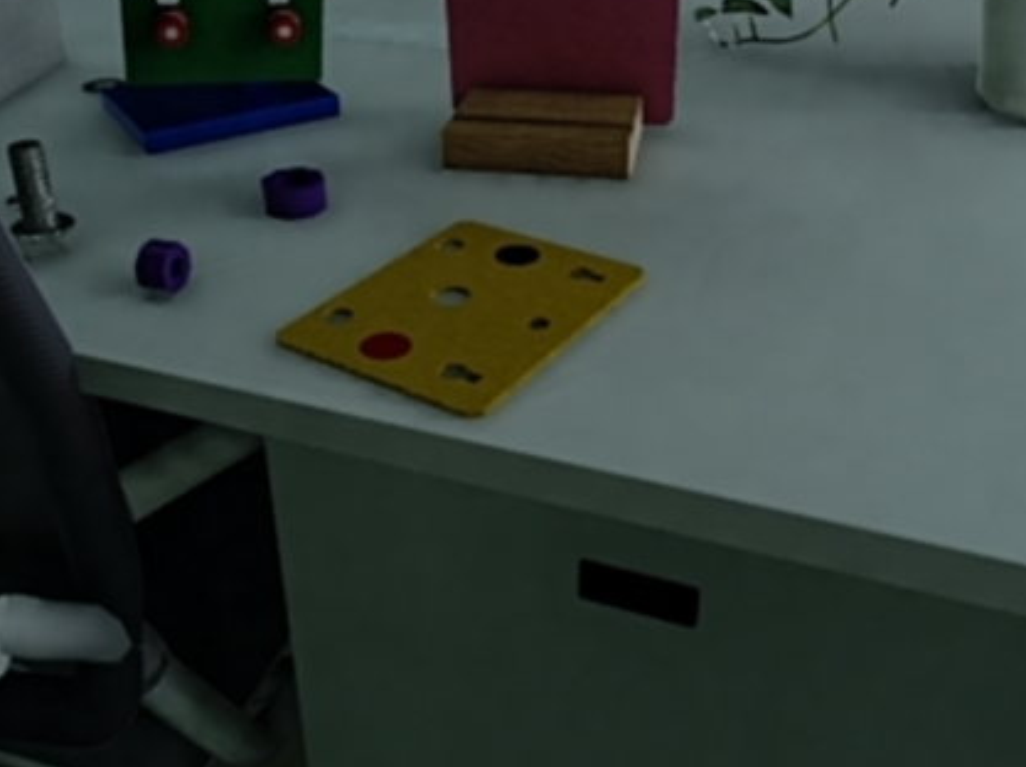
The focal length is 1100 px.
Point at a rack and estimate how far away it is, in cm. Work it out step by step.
Location: (562, 143)
Edge pixels: (442, 129), (639, 138)
Apparent span = √((639 - 442)² + (138 - 129)²) = 197 px
Physical span ≈ 13.6 cm
Depth = focal length · physical span / apparent span = 1100 · 13.6 / 197 = 75.9 cm
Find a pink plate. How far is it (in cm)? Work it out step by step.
Location: (513, 6)
Edge pixels: (448, 31), (678, 40)
Apparent span = √((678 - 448)² + (40 - 31)²) = 230 px
Physical span ≈ 17.0 cm
Depth = focal length · physical span / apparent span = 1100 · 17.0 / 230 = 81.3 cm
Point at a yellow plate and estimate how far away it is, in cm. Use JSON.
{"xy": [434, 342], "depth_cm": 54.9}
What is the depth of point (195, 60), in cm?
74.1
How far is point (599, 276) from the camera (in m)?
0.612
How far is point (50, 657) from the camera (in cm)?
58.5
